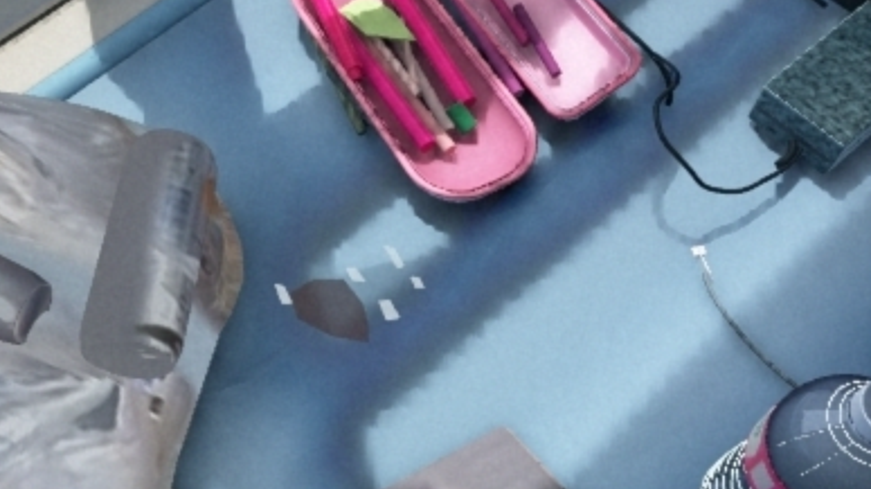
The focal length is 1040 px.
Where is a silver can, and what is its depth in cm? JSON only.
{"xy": [154, 215], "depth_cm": 59.9}
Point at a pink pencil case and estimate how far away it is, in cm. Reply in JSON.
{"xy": [548, 32], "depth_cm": 76.0}
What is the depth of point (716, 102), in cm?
75.3
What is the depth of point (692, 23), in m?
0.789
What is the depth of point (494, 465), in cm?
62.4
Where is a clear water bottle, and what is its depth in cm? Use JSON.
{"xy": [802, 472], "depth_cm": 46.1}
